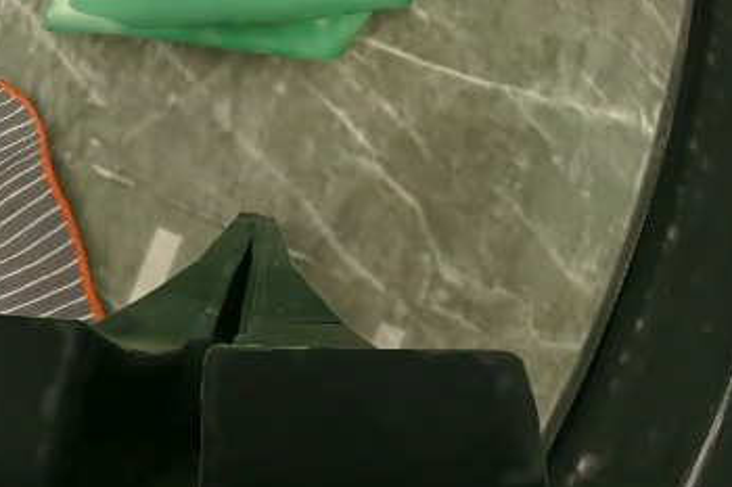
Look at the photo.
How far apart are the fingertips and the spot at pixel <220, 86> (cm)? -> 7.1 cm.
